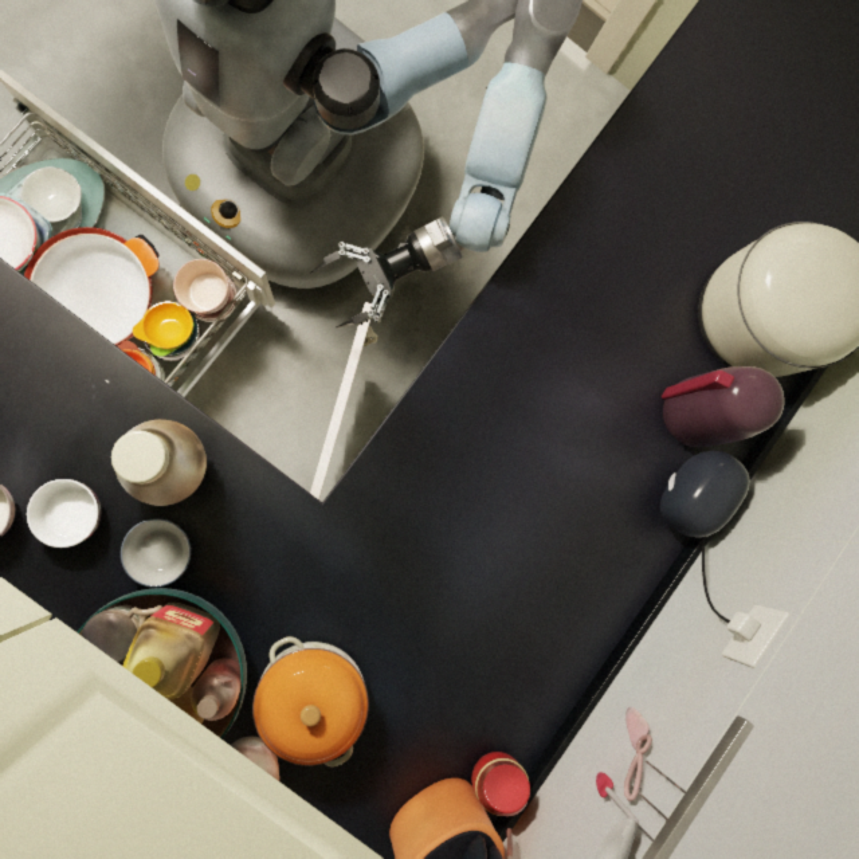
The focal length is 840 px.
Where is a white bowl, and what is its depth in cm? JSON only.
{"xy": [50, 520], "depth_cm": 134.8}
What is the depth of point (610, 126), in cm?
153.6
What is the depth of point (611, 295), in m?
1.509
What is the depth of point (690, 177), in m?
1.547
